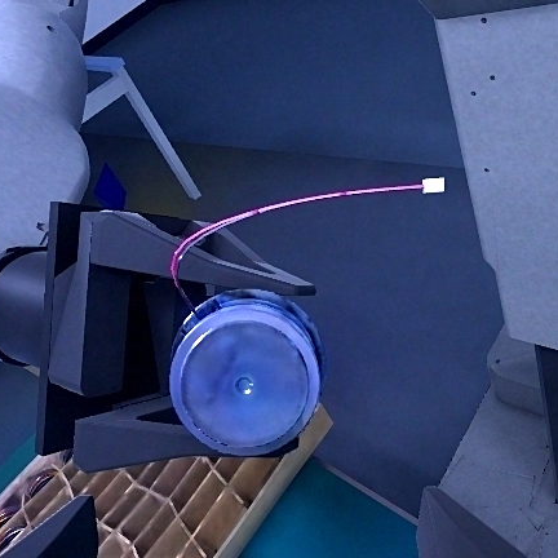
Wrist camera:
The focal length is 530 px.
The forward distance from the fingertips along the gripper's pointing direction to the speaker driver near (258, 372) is 5.2 cm.
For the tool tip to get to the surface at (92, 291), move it 6.4 cm to the left, 0.8 cm up and 10.1 cm forward.
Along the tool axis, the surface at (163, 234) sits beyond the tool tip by 10.3 cm.
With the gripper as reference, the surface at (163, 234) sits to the left.
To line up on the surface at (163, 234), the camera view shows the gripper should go up.
